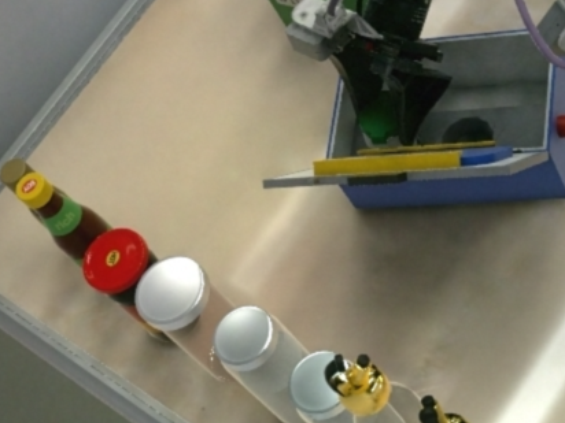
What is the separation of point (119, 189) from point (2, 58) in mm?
238

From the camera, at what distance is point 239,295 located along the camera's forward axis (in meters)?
1.405

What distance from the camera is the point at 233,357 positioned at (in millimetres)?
1193

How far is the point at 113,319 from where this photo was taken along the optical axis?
57.15 inches

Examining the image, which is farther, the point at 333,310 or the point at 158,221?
the point at 158,221

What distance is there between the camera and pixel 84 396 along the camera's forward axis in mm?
2362

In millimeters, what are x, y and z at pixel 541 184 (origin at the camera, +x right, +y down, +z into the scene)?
(244, -26, 1295)

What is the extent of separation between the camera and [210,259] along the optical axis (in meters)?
1.440

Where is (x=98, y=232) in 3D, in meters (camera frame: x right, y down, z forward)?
(-0.183, 0.020, 1.386)

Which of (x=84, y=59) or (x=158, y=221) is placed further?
(x=84, y=59)

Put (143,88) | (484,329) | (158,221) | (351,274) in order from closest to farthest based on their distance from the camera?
1. (484,329)
2. (351,274)
3. (158,221)
4. (143,88)

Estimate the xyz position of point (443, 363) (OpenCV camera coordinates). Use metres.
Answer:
(0.149, 0.141, 1.281)

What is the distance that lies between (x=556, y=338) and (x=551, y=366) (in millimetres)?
27

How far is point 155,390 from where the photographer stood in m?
1.389

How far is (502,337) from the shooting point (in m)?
1.270

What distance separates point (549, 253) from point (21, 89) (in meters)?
0.707

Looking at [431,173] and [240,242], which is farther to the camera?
[240,242]

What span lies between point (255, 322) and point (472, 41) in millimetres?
362

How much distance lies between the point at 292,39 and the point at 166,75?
15.50 inches

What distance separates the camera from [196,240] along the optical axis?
57.45 inches

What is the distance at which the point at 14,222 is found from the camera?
5.151ft

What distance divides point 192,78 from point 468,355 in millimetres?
493

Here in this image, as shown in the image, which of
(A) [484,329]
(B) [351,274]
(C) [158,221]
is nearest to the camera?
(A) [484,329]
